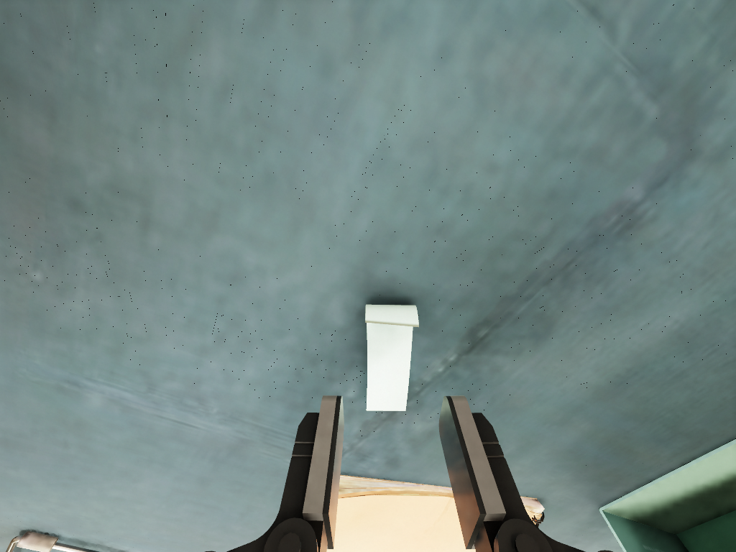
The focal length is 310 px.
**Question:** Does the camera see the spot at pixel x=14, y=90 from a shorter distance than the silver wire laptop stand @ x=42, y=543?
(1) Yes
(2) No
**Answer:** 1

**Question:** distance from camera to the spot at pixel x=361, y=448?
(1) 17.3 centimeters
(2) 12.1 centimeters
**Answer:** 1

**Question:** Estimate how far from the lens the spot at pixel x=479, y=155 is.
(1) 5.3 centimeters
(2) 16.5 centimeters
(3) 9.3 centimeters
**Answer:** 3

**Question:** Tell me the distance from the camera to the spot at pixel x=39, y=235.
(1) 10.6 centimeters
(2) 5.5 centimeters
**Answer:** 1

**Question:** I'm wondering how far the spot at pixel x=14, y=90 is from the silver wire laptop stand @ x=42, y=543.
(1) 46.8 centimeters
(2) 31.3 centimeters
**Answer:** 2

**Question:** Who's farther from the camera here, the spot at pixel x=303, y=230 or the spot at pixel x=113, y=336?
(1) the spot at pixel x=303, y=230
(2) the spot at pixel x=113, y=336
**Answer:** 2

